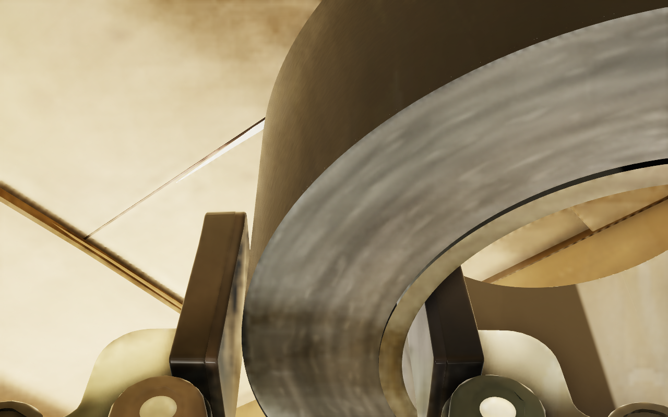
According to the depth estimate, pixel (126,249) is 24.7 cm from the camera.
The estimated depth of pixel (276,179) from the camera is 11.2 cm.
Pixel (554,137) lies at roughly 9.1 cm from the camera.
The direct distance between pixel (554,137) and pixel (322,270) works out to 3.7 cm.
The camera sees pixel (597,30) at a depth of 8.1 cm.
